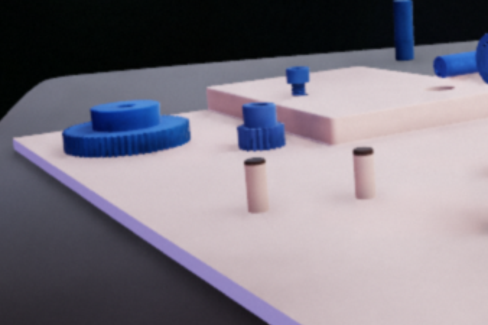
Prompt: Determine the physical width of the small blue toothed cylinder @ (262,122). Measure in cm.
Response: About 2.2 centimeters

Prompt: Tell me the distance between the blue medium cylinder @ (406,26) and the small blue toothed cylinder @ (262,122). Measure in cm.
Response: About 36.8 centimeters

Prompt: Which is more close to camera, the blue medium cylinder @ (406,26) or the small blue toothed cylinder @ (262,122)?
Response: The small blue toothed cylinder

